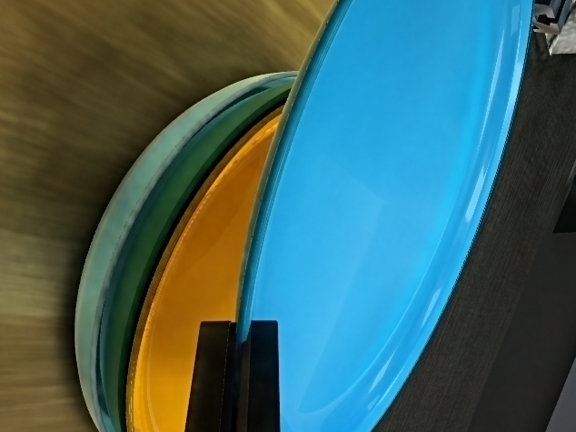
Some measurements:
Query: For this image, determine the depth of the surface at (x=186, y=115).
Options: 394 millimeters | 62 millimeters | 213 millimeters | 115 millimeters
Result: 213 millimeters
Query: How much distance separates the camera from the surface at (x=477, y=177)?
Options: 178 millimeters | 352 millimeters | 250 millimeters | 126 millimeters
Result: 250 millimeters
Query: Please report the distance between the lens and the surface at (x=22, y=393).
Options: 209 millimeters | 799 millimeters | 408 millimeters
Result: 209 millimeters
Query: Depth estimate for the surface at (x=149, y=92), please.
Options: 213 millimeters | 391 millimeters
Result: 213 millimeters
